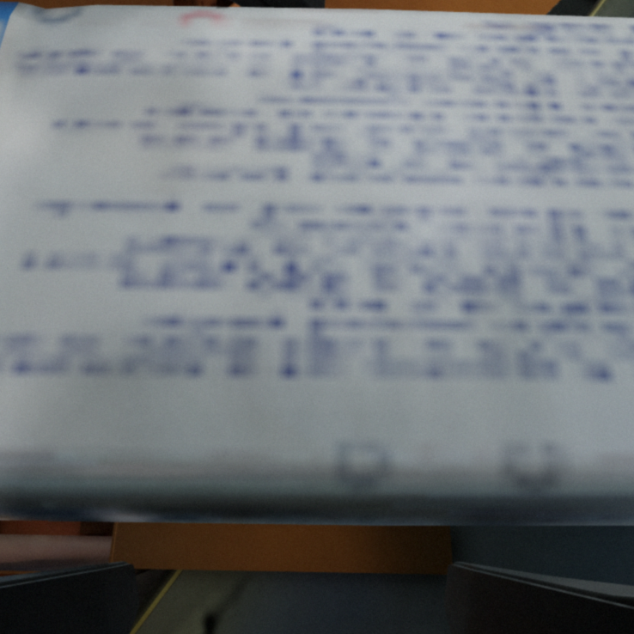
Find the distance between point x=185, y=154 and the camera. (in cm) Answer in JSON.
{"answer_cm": 7.8}

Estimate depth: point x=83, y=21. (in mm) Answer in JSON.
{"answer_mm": 87}

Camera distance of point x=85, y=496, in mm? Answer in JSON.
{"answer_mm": 65}

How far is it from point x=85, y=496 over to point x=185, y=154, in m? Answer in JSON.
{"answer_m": 0.048}

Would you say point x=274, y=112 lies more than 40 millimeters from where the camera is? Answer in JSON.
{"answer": true}

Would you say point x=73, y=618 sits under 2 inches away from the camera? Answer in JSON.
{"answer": false}

